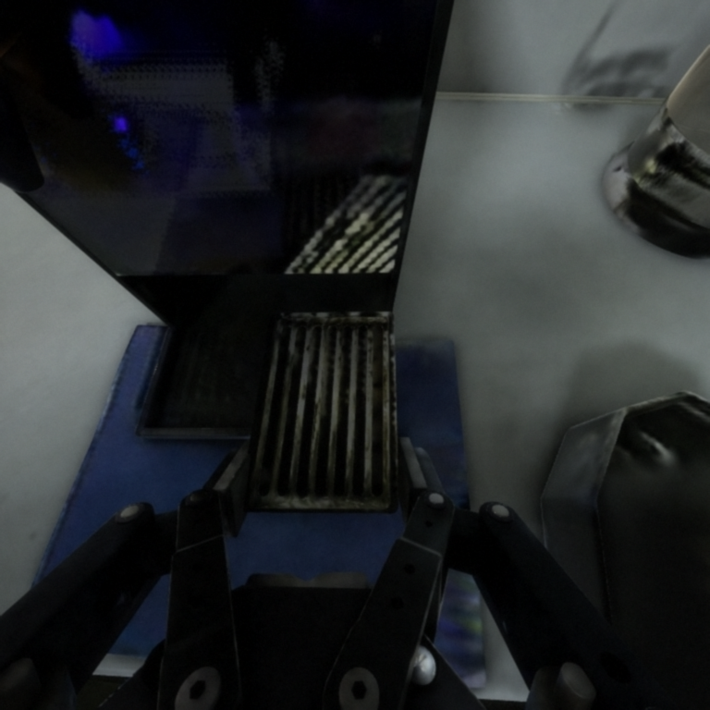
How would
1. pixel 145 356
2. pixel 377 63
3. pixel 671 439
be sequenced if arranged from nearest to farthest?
pixel 377 63
pixel 671 439
pixel 145 356

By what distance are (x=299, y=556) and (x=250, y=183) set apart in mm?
195

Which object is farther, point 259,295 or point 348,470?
point 259,295

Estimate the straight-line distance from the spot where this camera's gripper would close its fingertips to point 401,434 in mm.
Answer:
71

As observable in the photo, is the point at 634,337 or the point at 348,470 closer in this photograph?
the point at 348,470

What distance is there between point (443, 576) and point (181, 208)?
0.558ft

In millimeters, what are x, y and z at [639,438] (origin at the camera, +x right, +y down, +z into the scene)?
(166, 49, 174)

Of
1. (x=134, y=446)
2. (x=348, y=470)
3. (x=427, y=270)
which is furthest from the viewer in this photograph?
(x=427, y=270)

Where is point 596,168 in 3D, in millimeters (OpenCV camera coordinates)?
(270, -208, 333)

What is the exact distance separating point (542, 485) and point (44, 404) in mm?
356

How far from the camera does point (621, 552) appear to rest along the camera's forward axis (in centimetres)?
15.3

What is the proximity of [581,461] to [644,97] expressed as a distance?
509 mm

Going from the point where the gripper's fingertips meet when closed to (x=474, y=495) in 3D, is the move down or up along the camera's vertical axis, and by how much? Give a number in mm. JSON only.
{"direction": "down", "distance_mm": 44}

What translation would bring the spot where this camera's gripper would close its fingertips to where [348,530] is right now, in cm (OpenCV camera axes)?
(0.8, 5.9, 3.1)

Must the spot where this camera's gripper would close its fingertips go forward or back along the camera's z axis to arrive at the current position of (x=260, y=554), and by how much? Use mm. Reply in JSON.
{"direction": "forward", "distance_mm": 26}

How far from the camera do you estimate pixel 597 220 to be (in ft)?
0.983

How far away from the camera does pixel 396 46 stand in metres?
0.080

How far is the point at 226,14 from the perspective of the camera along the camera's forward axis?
0.246 feet

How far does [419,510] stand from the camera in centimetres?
9.5

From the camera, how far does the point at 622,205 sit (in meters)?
0.292

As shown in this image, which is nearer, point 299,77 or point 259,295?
point 299,77

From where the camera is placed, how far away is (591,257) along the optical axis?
0.279 meters

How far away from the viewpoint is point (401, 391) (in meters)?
0.218

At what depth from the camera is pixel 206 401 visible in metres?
0.209

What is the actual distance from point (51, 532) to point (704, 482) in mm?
383

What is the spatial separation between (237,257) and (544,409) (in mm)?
229

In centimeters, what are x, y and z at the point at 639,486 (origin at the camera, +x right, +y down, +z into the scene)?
(15.6, 7.2, 16.4)
